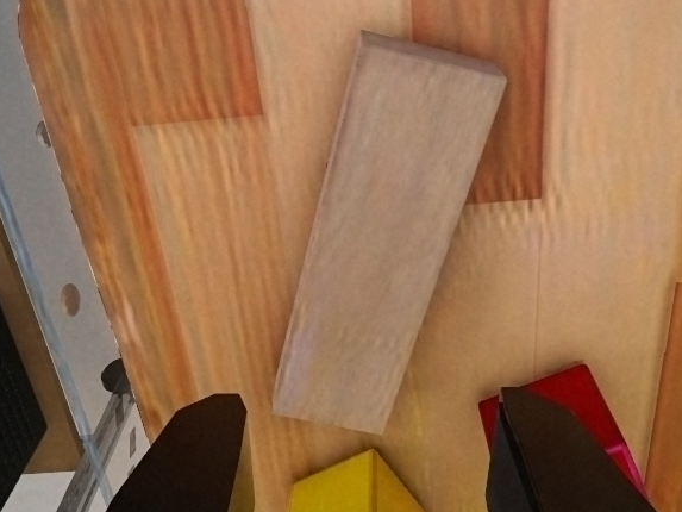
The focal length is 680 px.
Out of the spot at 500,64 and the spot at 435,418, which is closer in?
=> the spot at 500,64
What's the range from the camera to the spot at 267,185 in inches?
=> 6 inches
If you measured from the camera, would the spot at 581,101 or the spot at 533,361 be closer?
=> the spot at 581,101
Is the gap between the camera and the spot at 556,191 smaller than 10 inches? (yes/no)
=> yes
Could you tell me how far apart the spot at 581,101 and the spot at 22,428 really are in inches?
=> 24 inches
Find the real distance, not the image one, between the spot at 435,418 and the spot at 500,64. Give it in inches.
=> 4 inches
